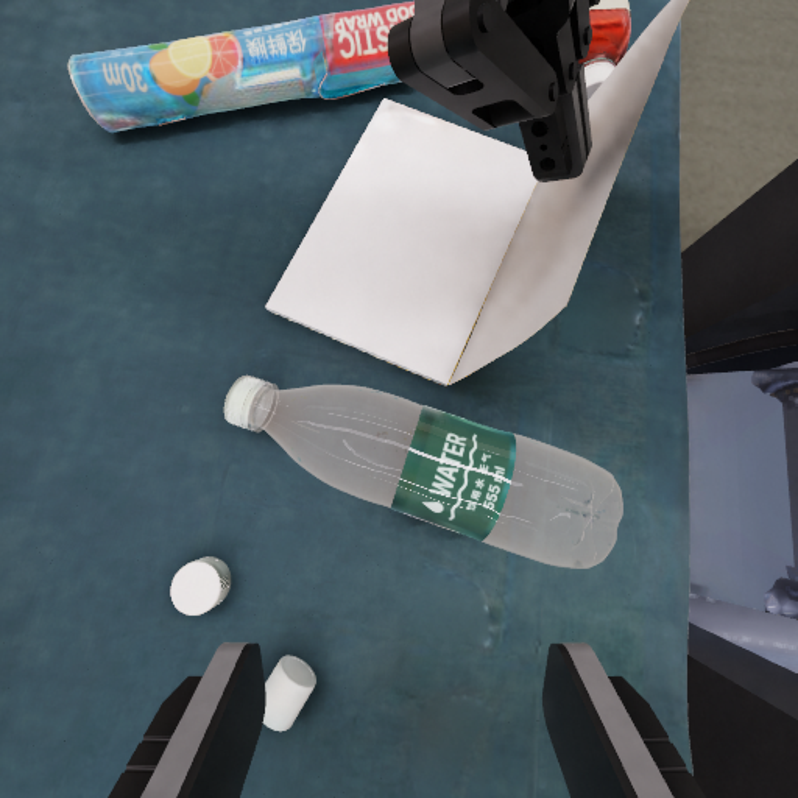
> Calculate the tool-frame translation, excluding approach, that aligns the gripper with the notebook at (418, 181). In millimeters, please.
The sideways and vertical offset from the gripper's axis to the notebook at (418, 181) is 14 mm to the right and 160 mm up.
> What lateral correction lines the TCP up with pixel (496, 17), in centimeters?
Estimate: 2.3 cm to the right.
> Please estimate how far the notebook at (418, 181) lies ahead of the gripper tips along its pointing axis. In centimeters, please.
27.8 cm forward.
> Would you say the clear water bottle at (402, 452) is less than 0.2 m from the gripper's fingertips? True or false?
true
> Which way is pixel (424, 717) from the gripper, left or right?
Right, I think.
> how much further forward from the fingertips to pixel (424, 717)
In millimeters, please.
Approx. 105 mm.
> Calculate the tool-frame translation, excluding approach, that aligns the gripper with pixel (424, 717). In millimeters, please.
In the end effector's frame, pointing the fingers straight at pixel (424, 717) calls for a shift of 14 mm to the right and 168 mm down.
